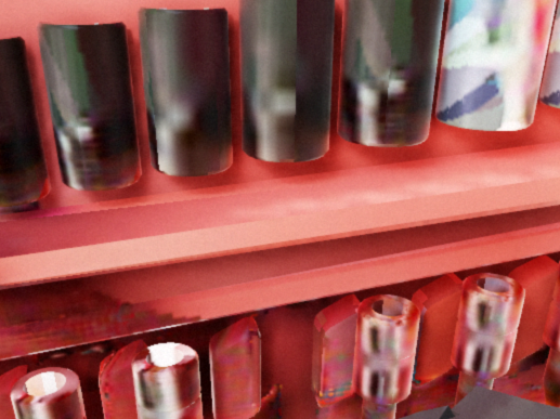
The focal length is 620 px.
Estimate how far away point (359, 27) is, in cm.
8.9
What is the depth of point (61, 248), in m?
0.088
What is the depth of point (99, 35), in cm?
8.2
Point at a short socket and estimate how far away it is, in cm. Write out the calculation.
Location: (98, 141)
Opposite edges: (80, 23), (98, 190)
Apparent span = sqrt((98 - 80)^2 + (190 - 23)^2) = 168 px
Real span: about 2.2 cm
Depth = focal length * real span / apparent span = 620 * 2.2 / 168 = 8.1 cm
